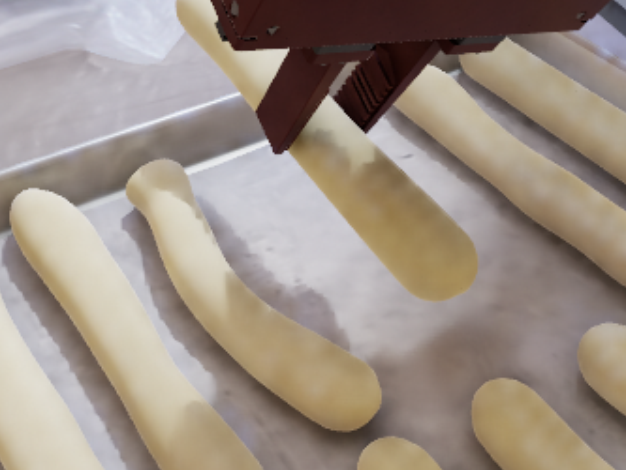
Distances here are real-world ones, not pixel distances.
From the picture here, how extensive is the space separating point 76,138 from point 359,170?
244 mm

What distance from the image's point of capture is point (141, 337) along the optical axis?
0.41 metres

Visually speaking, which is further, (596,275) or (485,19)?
(596,275)

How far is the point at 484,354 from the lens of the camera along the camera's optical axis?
41.8 centimetres

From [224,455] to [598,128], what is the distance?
0.877 feet

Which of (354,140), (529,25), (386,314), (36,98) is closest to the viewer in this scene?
(529,25)

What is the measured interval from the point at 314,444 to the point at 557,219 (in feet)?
0.54

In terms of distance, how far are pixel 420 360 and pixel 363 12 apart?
16.1 centimetres

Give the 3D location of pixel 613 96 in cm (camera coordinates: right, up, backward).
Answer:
(16.9, 7.8, -54.9)

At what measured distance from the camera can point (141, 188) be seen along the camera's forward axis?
48.9 centimetres

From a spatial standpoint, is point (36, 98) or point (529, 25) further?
point (36, 98)

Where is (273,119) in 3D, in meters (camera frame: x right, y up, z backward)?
(-0.016, 0.047, -0.412)

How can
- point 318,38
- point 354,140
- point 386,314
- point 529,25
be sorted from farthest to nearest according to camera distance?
point 386,314 > point 354,140 > point 529,25 > point 318,38

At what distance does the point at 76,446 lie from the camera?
1.206 feet

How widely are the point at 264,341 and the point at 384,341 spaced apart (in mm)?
58

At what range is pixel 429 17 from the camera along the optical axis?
341 millimetres

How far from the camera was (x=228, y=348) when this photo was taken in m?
0.41

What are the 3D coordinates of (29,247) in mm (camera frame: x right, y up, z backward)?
(-128, -6, -463)

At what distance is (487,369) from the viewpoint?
412mm

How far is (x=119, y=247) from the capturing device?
487mm

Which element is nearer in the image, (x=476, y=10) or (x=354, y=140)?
(x=476, y=10)

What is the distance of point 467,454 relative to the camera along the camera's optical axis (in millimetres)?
378

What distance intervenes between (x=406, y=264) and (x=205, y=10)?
0.570 ft
